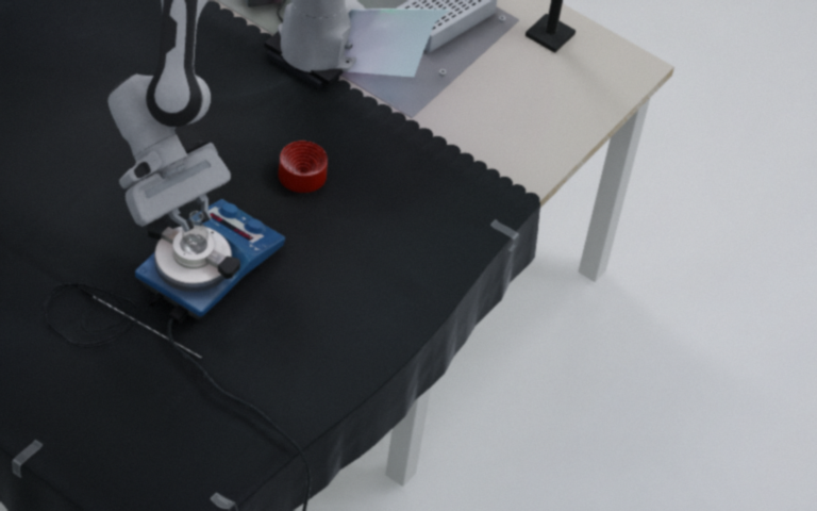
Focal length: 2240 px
How wide must the gripper open to fit around the red flask stand in metres?

0.09 m.

For this image, determine the depth of the blue hotplate stirrer at x=248, y=244. Measure in metres.

4.28 m.

Measure the straight-line distance from the blue hotplate stirrer at x=248, y=244 to the round bottom flask at x=201, y=232. Measure in metres.

0.15 m.

